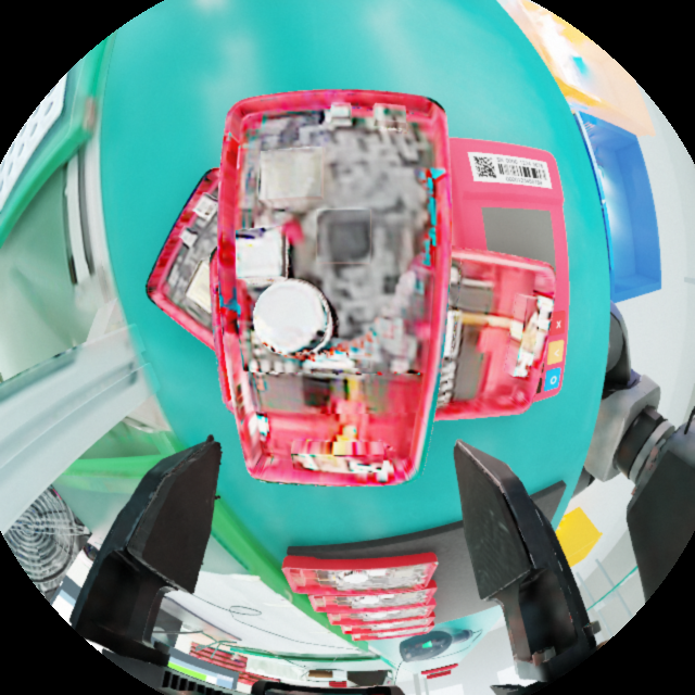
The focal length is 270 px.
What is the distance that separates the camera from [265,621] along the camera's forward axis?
0.210m

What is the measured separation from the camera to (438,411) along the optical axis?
0.099 meters

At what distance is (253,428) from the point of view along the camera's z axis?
0.291 ft

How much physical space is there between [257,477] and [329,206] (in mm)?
92

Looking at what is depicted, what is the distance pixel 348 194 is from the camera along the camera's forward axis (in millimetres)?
65

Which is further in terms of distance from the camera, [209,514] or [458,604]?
[458,604]

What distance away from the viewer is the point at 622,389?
202mm

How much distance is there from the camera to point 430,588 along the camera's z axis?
0.181m

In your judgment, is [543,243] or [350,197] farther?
[543,243]

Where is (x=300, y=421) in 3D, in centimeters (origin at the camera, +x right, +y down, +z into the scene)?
(-1.6, 2.6, 9.1)

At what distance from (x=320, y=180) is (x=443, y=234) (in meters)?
0.035

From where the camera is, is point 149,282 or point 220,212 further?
point 149,282

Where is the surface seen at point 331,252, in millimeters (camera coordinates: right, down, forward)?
(-4, -25, 68)

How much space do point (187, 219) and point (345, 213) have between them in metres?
0.072

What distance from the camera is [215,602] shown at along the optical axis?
0.637 feet

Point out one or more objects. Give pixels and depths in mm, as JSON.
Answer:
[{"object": "white sheet", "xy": [270, 602], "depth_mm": 181}]

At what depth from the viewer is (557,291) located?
3.86 inches

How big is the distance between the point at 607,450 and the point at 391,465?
32.0cm
